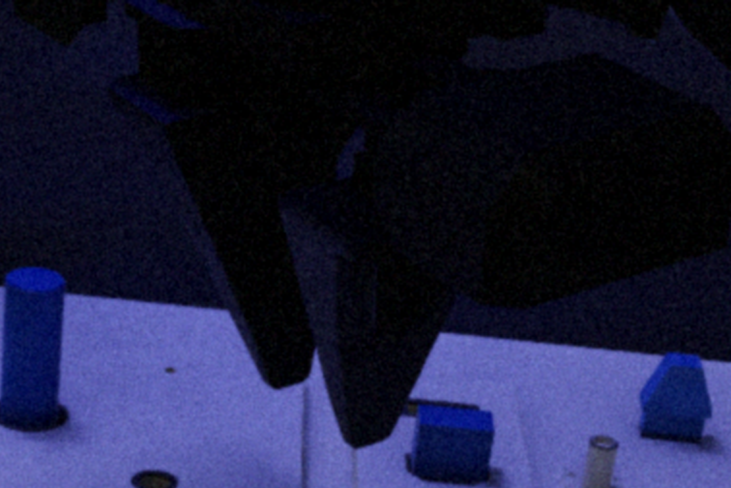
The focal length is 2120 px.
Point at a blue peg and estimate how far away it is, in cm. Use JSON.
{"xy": [31, 349], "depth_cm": 57.2}
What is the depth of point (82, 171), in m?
0.798
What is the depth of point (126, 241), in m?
0.745
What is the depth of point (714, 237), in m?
0.401
